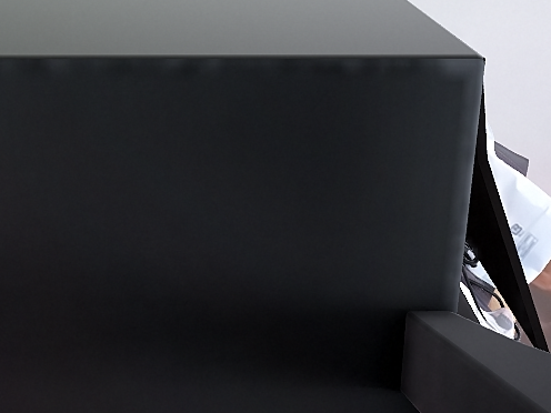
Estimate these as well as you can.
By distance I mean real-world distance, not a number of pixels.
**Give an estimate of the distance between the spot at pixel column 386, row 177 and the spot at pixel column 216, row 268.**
The spot at pixel column 386, row 177 and the spot at pixel column 216, row 268 sit about 2.0 cm from each other.

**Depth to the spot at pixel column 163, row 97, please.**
From where the picture was taken, the spot at pixel column 163, row 97 is about 8.2 cm away.

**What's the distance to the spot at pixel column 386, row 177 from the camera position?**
The distance between the lens and the spot at pixel column 386, row 177 is 8.7 cm.

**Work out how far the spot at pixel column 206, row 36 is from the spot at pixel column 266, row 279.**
The real-world distance between the spot at pixel column 206, row 36 and the spot at pixel column 266, row 279 is approximately 2.7 cm.

